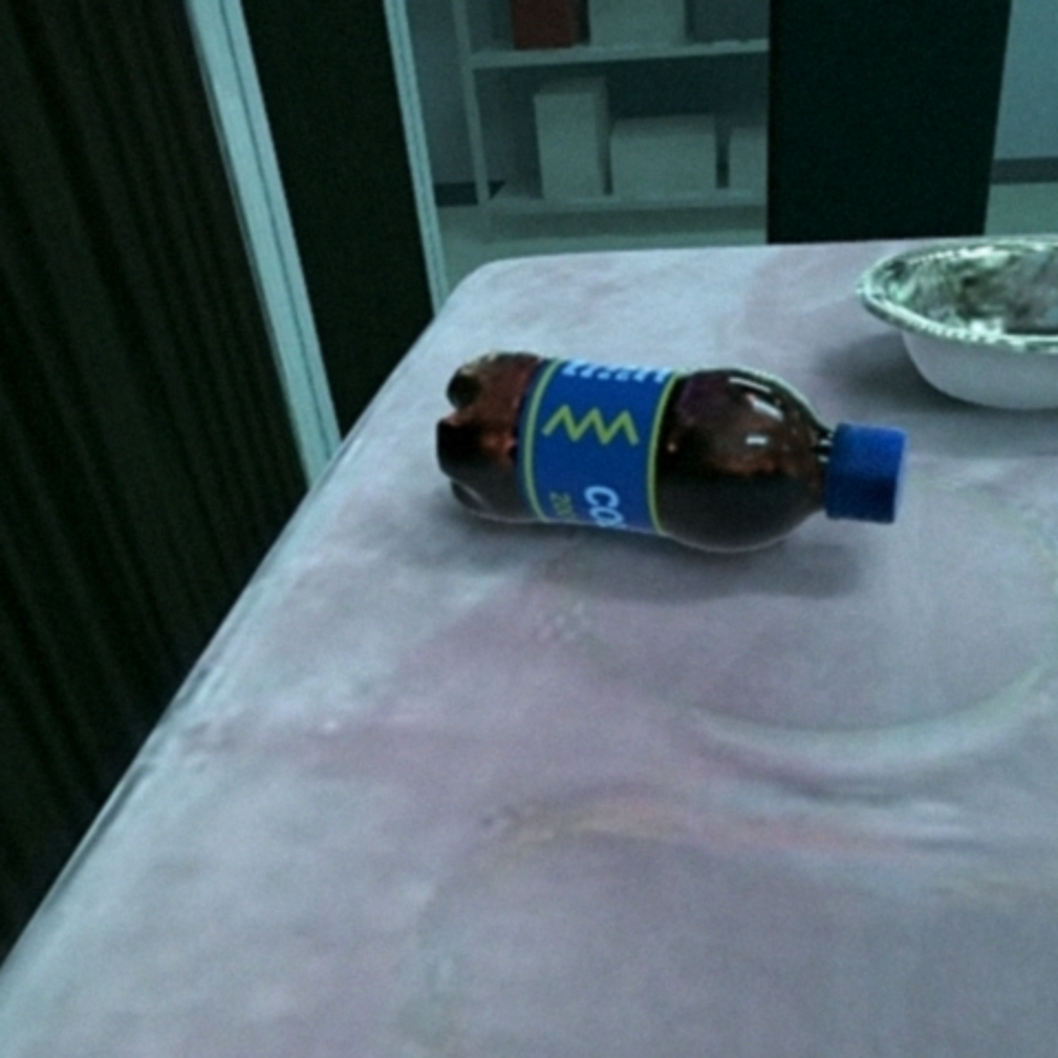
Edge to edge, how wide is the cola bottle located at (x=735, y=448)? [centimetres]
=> 5.1
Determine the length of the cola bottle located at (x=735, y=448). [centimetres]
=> 12.1
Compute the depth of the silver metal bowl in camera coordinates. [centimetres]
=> 46.9
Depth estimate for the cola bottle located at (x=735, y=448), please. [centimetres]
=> 30.3
